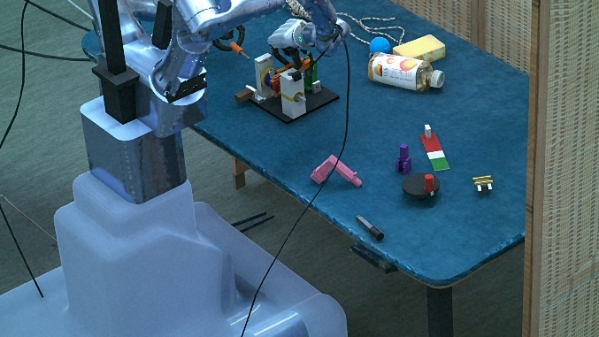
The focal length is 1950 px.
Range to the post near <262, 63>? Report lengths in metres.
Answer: About 4.6 m.
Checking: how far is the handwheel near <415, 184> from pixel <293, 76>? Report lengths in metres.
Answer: About 0.4 m.
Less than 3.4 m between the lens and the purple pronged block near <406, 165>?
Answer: No.
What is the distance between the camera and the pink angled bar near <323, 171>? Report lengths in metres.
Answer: About 4.3 m.
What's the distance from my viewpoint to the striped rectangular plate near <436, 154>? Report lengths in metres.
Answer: About 4.4 m.
